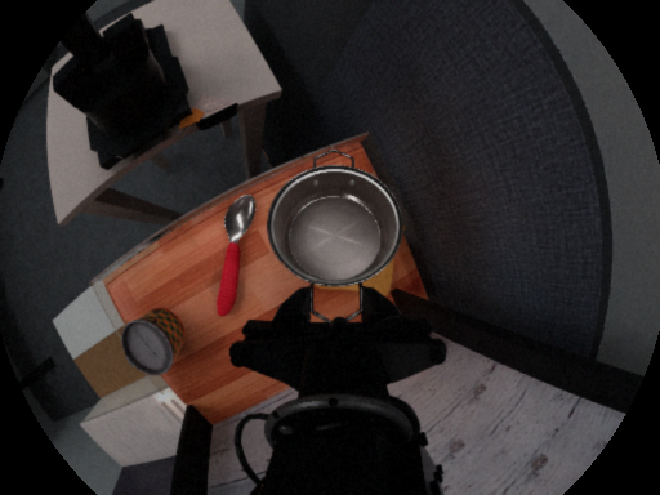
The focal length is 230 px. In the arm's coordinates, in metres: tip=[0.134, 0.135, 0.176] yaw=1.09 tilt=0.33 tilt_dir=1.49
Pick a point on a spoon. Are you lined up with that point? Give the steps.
Spoon: pixel (244, 212)
Spot straight below the gripper: (301, 275)
Gap right in the picture ≈ -0.069 m
Gap up in the picture ≈ 0.078 m
Picture right, in the arm's axes = (cos(yaw), sin(yaw)) = (cos(1.09), sin(1.09)) = (0.462, 0.887)
Picture up, in the arm's axes = (-sin(yaw), cos(yaw)) = (-0.887, 0.462)
Move = gap right × picture right + gap up × picture up = -0.069 × (0.462, 0.887) + 0.078 × (-0.887, 0.462) = (-0.101, -0.025) m
New position = tip + move = (0.134, 0.135) + (-0.101, -0.025) = (0.033, 0.110) m
Distance to move = √((-0.101)² + (-0.025)²) = 0.104 m
Lined up (within 0.02 m)? 0.104 ≥ 0.02, so no
